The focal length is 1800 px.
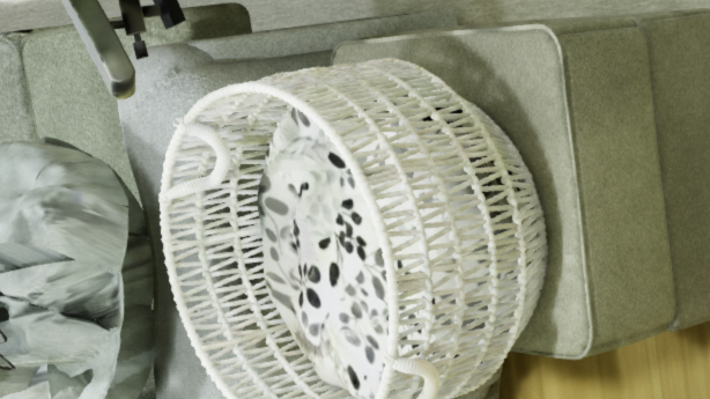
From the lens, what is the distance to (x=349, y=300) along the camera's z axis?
2.581 meters

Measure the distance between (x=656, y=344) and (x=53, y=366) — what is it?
97.3 cm

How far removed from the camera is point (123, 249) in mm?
2704

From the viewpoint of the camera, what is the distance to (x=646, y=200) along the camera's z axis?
2.517 metres

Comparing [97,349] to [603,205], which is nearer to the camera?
[603,205]

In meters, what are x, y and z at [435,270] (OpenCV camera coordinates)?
(0.103, 0.090, 2.308)

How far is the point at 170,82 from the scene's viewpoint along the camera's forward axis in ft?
8.984

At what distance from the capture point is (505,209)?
2.402m

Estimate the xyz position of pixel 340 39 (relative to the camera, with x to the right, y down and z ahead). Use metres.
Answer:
(-0.024, -0.261, 2.949)

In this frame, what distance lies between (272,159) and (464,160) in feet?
1.260

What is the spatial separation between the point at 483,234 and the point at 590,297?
0.190 meters

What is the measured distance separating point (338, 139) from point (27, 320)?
64.5 cm

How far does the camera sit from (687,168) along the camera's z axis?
258.1cm

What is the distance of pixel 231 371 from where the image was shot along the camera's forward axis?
108.83 inches

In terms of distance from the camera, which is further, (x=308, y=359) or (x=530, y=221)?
(x=308, y=359)

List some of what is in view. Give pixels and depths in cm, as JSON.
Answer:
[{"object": "white woven basket", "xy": [419, 375], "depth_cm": 235.0}]

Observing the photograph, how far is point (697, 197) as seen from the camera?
259.5 centimetres
